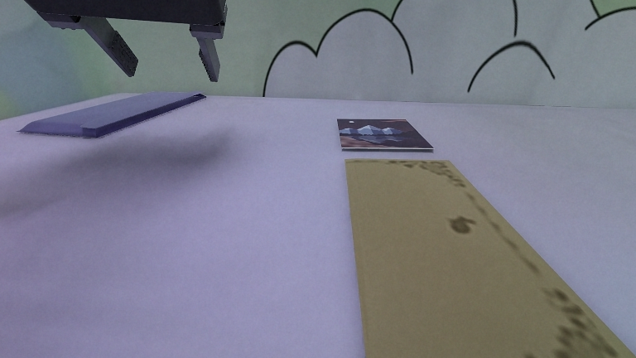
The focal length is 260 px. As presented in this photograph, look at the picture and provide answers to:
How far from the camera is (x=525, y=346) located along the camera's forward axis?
0.298 feet

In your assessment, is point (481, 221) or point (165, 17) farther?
point (165, 17)

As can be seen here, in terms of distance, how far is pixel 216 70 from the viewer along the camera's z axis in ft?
0.915

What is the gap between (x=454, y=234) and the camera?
14.3 centimetres

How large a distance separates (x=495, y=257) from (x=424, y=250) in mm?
33

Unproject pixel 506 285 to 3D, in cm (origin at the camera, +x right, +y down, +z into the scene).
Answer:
(8.1, 4.6, 11.3)

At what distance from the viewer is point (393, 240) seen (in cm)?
13.8

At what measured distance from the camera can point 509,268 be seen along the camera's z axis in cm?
12.2

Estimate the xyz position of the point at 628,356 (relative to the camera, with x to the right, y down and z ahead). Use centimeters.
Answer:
(10.4, 6.0, 8.8)

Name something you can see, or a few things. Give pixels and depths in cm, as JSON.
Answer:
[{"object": "flat purple rectangle", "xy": [89, 123], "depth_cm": 29.7}]

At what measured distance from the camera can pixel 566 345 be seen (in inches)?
3.59

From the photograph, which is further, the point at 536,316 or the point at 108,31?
the point at 108,31

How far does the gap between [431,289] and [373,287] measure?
0.080 ft

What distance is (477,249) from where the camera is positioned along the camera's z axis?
5.23 inches

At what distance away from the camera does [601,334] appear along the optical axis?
0.311 ft

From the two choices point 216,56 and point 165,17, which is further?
point 216,56

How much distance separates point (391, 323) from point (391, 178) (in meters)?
0.117

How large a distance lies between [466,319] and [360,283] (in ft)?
0.136
